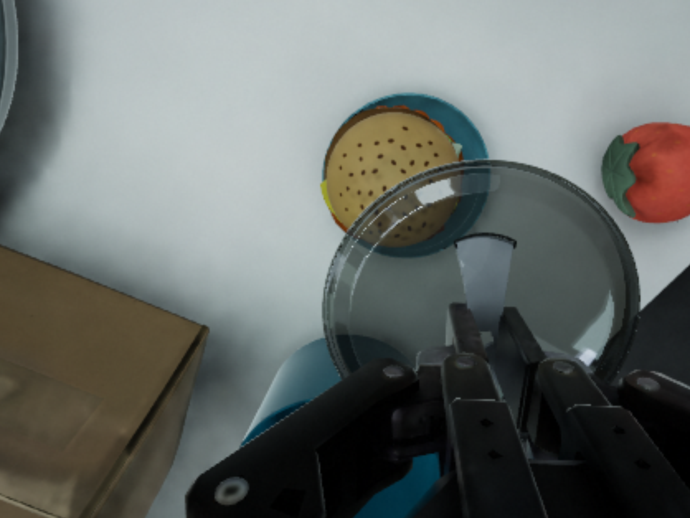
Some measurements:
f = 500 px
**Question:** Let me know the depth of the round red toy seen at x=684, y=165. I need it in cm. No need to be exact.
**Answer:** It's 23 cm away.

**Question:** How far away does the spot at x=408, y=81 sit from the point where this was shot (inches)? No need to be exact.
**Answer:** Estimated at 11 in.

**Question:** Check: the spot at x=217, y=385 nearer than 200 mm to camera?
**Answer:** no

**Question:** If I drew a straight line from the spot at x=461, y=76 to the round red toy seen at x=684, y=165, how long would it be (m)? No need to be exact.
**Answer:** I'd say 0.12 m.

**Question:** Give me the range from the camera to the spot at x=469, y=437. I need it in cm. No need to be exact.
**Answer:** It's roughly 9 cm from the lens.

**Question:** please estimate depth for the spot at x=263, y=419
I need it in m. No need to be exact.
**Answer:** 0.25 m from the camera.

